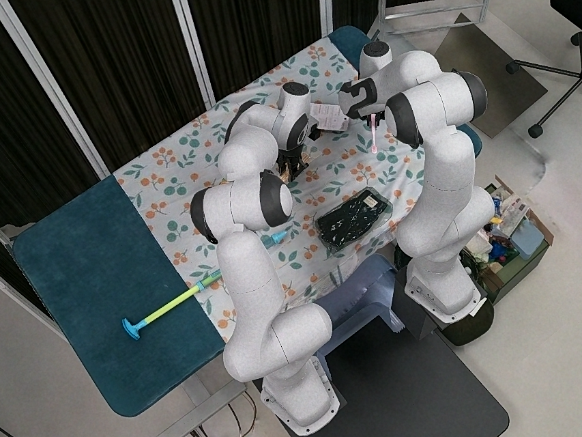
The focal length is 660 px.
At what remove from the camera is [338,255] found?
196.3 cm

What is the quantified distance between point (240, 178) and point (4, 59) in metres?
1.039

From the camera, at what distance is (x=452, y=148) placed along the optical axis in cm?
135.2

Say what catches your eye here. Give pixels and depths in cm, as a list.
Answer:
- long plastic toy tube (211,278): 193.0 cm
- light blue box (526,240): 243.3 cm

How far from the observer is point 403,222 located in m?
1.574

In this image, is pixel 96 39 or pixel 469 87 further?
pixel 96 39

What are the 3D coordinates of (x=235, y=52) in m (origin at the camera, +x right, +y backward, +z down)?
(-0.215, -2.598, -0.645)

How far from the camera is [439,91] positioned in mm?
1350

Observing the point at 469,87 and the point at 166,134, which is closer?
the point at 469,87

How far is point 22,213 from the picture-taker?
8.746ft

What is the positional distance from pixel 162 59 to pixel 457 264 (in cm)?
133.1

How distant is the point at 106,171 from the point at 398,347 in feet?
4.280

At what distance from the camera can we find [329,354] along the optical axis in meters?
2.390

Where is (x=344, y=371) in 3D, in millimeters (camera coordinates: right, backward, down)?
(190, -2359, 543)

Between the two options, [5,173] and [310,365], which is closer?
[310,365]

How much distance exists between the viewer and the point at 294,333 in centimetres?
145.2

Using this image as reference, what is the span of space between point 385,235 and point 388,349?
0.553 meters

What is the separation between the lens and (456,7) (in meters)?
3.136
